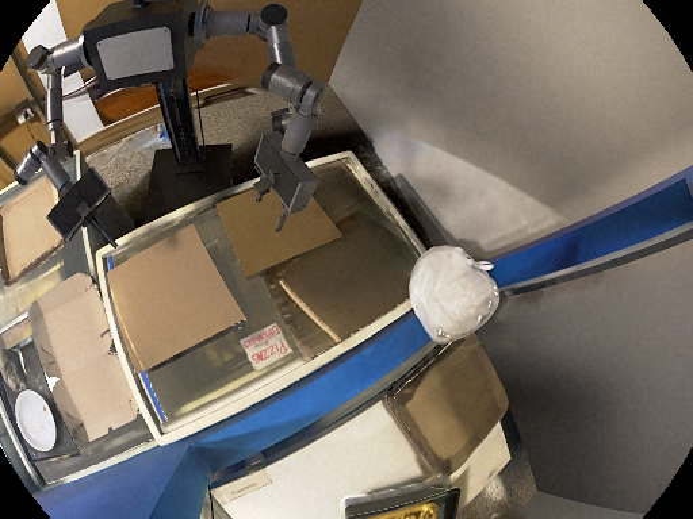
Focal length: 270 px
<question>How distant is the white plastic bag near (448, 276) from the brown cardboard box near (172, 280), in millimeters?</question>
<answer>758 millimeters.</answer>
<question>Find the distance between the flat box blank near (81, 371) and the spot at pixel (184, 104). I need it in millimeters.</question>
<answer>1119 millimeters.</answer>
<question>How far into the scene is the spot at pixel (215, 187), counting from the camera, in millimeters?</question>
<answer>1335 millimeters.</answer>
